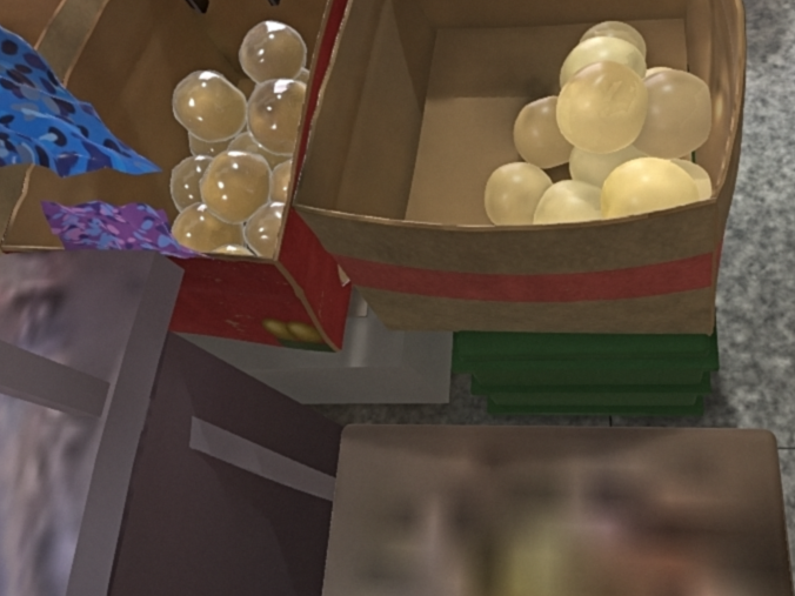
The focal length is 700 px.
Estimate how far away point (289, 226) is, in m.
0.626
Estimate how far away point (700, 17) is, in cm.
74.9
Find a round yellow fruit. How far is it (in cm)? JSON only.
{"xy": [278, 58], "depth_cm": 82.9}
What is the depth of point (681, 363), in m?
0.724
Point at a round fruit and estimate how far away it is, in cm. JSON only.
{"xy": [667, 126], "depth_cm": 64.3}
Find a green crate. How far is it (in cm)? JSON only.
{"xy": [625, 376], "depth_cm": 80.0}
